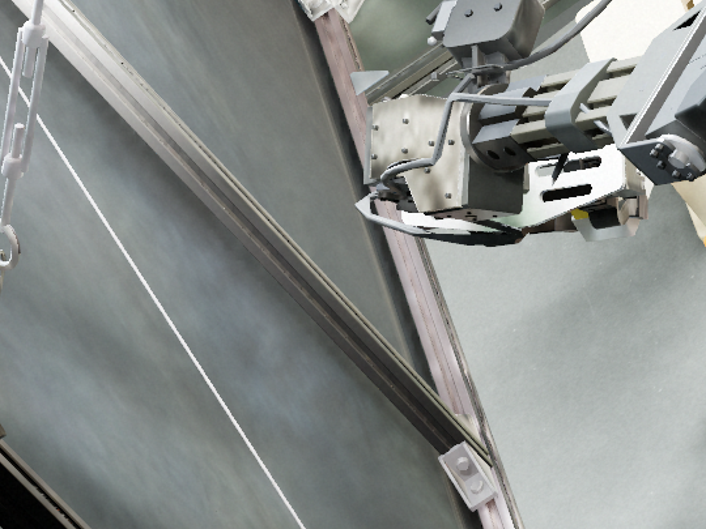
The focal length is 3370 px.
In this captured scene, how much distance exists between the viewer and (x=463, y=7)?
6.399 feet

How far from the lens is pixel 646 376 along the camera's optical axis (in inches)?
83.66

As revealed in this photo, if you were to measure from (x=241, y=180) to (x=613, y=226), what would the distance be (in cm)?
27.5

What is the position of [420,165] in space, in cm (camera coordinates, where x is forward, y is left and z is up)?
(175.5, -3.5, 5.2)

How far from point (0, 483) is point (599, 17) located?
3.129 feet

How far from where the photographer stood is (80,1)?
2.034m

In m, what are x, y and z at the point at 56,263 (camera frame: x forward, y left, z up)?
(1.682, 0.147, 0.001)

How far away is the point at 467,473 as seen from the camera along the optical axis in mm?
2123

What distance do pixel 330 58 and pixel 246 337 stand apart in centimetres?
67.4

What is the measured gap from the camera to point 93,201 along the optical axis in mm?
1757

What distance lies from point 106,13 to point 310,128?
340 mm

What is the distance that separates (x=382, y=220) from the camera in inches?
75.99

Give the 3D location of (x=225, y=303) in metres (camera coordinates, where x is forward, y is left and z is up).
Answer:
(1.910, 0.072, -0.022)

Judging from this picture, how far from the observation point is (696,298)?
2.145 meters

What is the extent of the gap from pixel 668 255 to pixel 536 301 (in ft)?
0.336

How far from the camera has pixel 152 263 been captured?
1830 mm

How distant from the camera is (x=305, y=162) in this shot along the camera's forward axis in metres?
2.305

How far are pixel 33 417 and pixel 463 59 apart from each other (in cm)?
50.7
